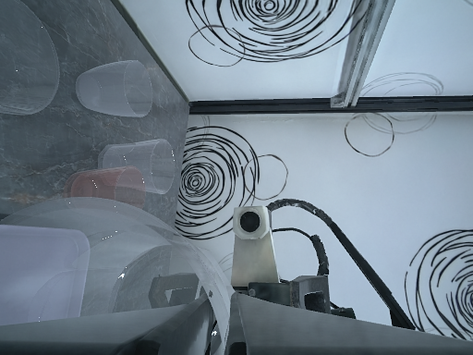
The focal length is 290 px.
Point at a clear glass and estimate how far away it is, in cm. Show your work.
Pixel: (114, 98)
Edge pixels: (114, 62), (114, 115)
Size in the image = 115 - 62 = 53 px
True size ≈ 6.6 cm
Depth = focal length × true size / size in the image = 290 × 6.6 / 53 = 36.1 cm
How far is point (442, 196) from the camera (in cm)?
67.7
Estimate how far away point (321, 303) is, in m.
0.228
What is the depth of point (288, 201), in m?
0.407
